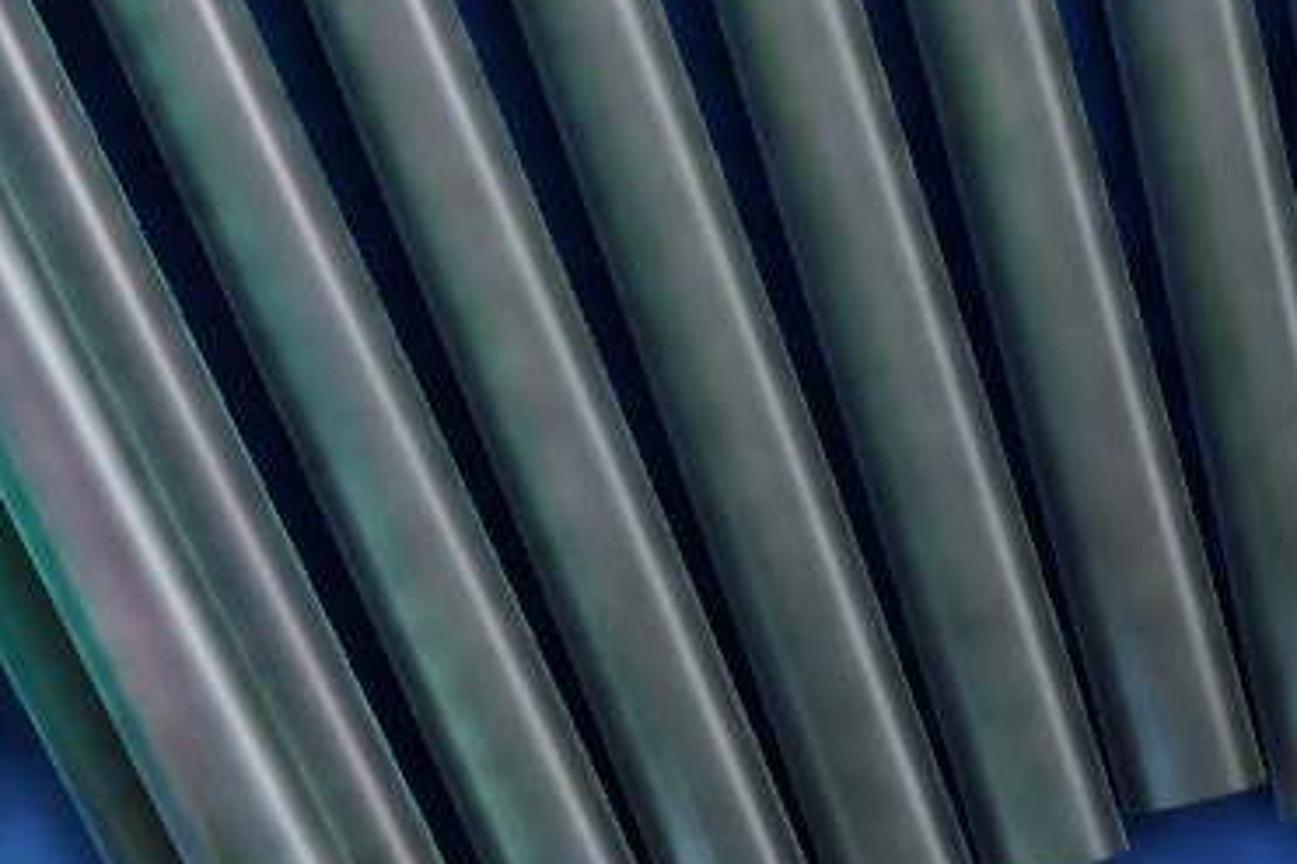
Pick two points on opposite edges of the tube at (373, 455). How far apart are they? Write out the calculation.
Real span ~ 2.3 cm
Edge pixels: (311, 484), (436, 427)
Apparent span = sqrt((436 - 311)**2 + (484 - 427)**2) = 137 px
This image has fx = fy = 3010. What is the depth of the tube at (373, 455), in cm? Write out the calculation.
Distance from the camera = focal length * real span / apparent span = 3010 * 2.3 / 137 = 50.5 cm
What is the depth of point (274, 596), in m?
0.497
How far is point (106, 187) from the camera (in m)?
0.508
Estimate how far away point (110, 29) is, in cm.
51.2
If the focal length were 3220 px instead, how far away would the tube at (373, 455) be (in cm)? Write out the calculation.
Distance from the camera = focal length * real span / apparent span = 3220 * 2.3 / 137 = 54.1 cm
